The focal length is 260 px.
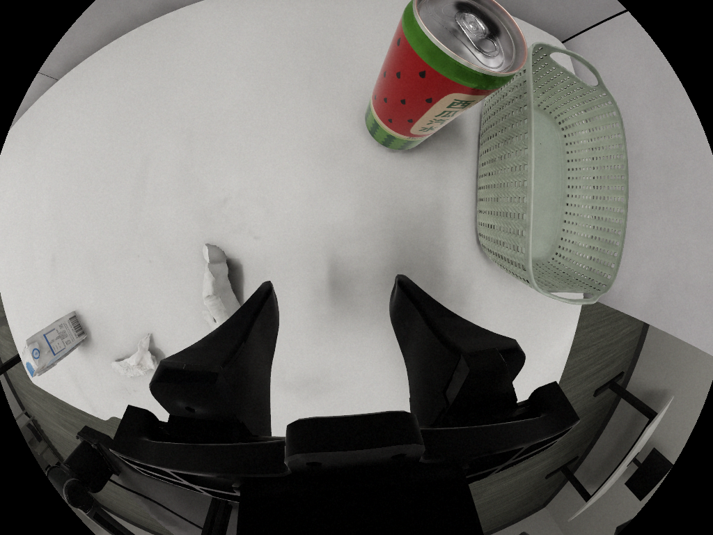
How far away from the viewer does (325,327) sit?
0.239 meters

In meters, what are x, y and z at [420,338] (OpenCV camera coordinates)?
(0.023, 0.025, 0.087)

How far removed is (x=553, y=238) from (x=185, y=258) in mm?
398

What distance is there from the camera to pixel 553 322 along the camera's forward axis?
27.0cm

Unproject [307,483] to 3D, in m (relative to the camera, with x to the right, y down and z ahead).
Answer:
(-0.008, 0.035, 0.031)

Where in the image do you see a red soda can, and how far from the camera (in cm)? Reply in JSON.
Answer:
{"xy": [464, 55], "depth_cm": 7.0}

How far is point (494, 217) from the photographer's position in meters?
0.180

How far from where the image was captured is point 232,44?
0.168m

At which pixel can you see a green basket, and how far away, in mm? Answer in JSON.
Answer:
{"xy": [527, 200], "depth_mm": 137}

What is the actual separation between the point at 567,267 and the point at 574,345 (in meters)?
1.713

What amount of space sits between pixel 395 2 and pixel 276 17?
128 mm

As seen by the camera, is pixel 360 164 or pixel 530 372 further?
pixel 530 372

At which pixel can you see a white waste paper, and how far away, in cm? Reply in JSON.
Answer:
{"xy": [216, 299], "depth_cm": 18.5}

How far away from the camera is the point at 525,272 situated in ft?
0.494

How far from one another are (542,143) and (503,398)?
286 millimetres

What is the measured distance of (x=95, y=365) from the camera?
0.223m

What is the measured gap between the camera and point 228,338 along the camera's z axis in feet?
0.233

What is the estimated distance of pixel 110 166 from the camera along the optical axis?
17.8cm

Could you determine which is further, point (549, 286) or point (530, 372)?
point (530, 372)

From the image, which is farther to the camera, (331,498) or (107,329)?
(107,329)
